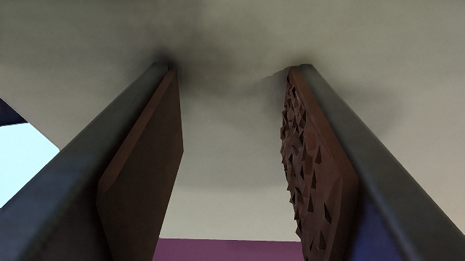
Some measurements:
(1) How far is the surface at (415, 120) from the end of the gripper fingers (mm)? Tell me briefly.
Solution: 61 mm in a straight line.
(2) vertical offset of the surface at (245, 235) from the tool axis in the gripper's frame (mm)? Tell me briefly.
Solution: The gripper should go 181 mm down.
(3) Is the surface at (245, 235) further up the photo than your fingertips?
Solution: No.
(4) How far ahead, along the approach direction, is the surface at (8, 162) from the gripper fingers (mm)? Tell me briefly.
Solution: Roughly 201 mm.
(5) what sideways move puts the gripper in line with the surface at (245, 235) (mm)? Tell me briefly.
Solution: Should be 10 mm to the right.
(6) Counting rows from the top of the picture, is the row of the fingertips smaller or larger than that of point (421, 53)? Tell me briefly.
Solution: The row number is larger for the fingertips.
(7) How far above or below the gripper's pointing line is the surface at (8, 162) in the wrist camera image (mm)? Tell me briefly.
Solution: Nudge it 153 mm down.
